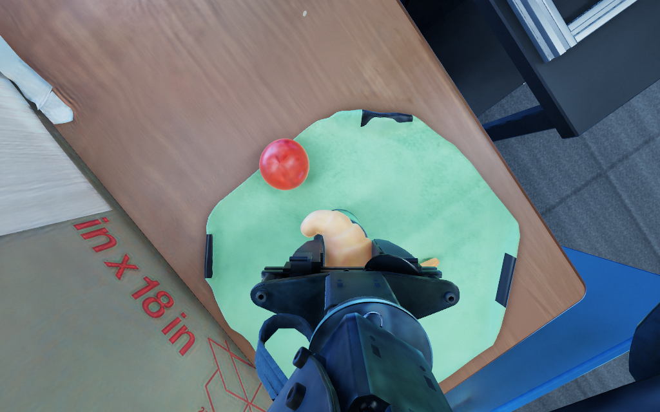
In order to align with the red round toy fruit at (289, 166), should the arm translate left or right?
left
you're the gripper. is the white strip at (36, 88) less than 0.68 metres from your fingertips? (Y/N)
Y
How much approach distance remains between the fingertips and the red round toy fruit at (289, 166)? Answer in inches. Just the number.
1.5
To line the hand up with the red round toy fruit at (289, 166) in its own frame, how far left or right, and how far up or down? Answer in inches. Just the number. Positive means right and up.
[-1.8, 2.6]
